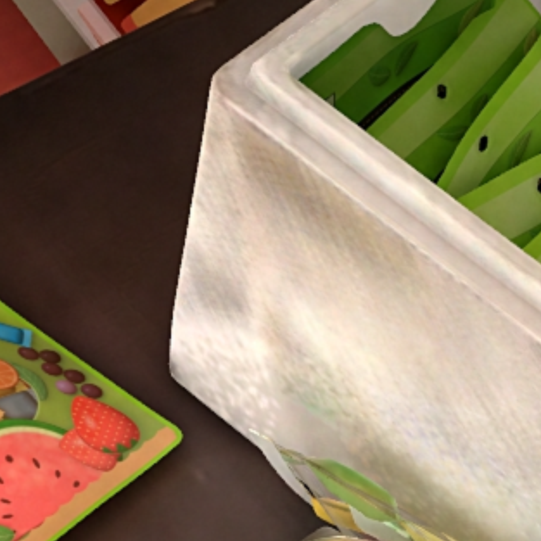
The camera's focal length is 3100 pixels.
**Question:** What's the distance from my viewpoint to point 275,75?
**Answer:** Depth: 41.4 in.

**Question:** Who's farther from the camera here, point 146,116 or point 438,327?
**Answer:** Point 146,116 lies farther out.

**Question:** What's the range from the camera to point 273,291?
**Answer:** The depth is 43.4 in.

**Question:** Along the viewing direction, how far away is point 215,128?
**Answer:** I'd estimate 42.1 in.

